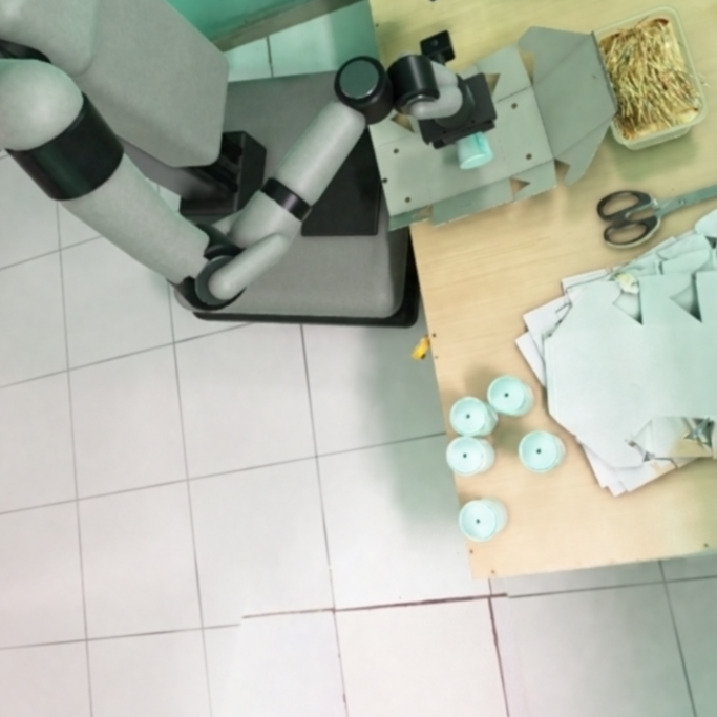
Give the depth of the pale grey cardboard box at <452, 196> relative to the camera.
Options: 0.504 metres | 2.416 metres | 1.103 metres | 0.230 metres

1.103 metres

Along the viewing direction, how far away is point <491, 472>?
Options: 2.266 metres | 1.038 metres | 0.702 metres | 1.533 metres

1.038 metres

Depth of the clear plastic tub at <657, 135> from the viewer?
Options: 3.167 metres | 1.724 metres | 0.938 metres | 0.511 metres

0.938 metres

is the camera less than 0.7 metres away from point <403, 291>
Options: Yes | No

No

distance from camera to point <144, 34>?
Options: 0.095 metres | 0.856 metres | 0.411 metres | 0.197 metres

0.856 metres

